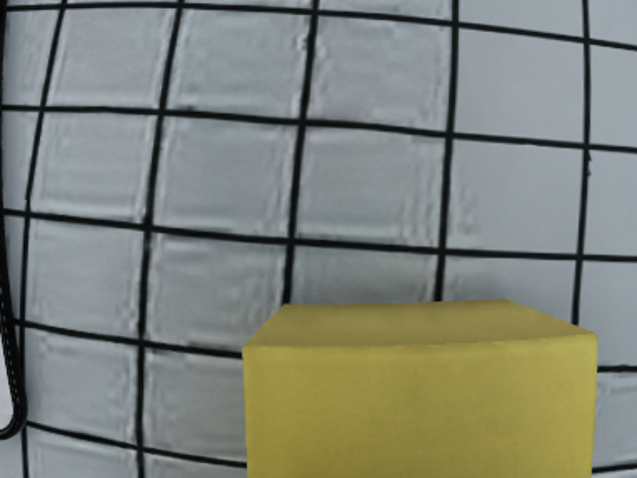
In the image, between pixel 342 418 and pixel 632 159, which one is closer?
pixel 342 418

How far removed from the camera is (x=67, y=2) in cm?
18.3

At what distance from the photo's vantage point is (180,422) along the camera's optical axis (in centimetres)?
18.0

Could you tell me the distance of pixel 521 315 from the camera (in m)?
0.135

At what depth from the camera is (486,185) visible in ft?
0.575

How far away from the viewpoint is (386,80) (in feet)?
0.581

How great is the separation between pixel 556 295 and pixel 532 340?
7.8 cm

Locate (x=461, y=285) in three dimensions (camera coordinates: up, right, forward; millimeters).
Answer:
(-15, 45, 176)

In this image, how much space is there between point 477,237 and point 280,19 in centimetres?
9.8

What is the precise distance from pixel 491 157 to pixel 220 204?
89 mm

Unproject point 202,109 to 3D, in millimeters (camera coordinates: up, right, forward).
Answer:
(42, -39, 180)

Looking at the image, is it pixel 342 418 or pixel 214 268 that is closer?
pixel 342 418

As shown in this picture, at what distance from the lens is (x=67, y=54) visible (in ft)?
0.600

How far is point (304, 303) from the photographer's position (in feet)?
0.584

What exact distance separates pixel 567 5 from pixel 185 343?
0.176m

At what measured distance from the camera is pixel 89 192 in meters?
0.182
